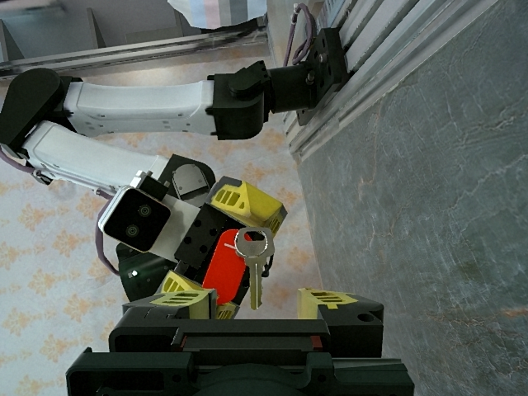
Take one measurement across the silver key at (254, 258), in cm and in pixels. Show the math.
Real span ~ 5.1 cm
Edge pixels: (254, 227), (254, 309)
Span in the image = 309 - 227 = 82 px
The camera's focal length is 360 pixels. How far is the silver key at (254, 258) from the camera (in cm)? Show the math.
Depth = focal length * real span / span in the image = 360 * 5.1 / 82 = 22.4 cm
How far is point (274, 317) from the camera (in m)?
0.812
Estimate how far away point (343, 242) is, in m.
0.566
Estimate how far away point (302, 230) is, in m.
0.833
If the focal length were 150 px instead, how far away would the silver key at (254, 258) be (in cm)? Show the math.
Depth = focal length * real span / span in the image = 150 * 5.1 / 82 = 9.3 cm
